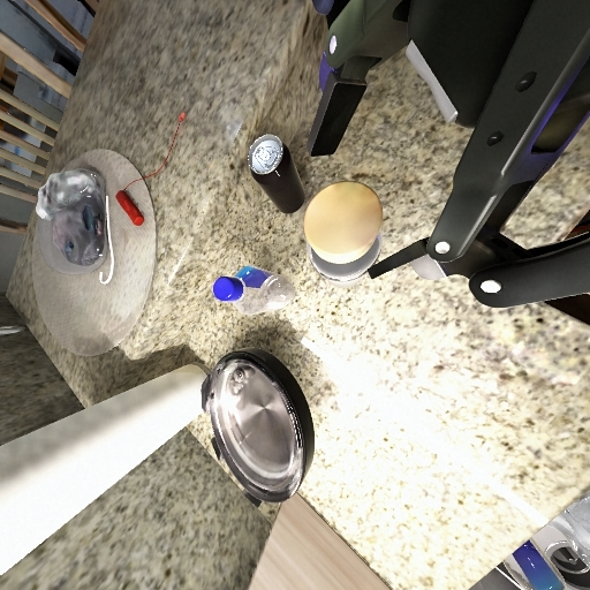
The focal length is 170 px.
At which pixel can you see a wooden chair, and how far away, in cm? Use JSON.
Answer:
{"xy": [22, 57], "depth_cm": 40.7}

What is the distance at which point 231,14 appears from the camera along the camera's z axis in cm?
26.6

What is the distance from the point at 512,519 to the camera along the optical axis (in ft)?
0.846

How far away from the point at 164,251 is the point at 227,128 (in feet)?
0.742

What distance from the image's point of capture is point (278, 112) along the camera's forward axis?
29.8cm

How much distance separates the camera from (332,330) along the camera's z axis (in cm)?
33.4

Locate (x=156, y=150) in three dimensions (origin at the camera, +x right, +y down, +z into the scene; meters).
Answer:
(-0.253, -0.263, 0.310)

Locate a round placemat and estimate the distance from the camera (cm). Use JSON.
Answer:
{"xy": [65, 297], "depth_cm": 37.9}

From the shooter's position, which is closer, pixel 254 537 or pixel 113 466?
pixel 113 466

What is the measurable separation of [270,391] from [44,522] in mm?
258

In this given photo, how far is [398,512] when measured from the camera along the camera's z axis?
0.987ft

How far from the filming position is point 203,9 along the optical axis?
0.281 metres

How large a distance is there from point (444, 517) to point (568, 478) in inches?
7.17

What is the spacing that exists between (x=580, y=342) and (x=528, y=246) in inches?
5.90

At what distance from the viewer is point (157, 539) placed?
27.9 centimetres

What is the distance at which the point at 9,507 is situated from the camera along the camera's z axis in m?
0.160

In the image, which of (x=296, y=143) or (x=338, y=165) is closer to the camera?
(x=338, y=165)

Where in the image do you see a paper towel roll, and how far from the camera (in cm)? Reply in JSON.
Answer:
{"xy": [40, 458], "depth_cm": 18.6}

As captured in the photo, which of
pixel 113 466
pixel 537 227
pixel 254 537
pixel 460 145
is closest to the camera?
pixel 113 466

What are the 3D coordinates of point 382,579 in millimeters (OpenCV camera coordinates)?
(157, 513, 308)
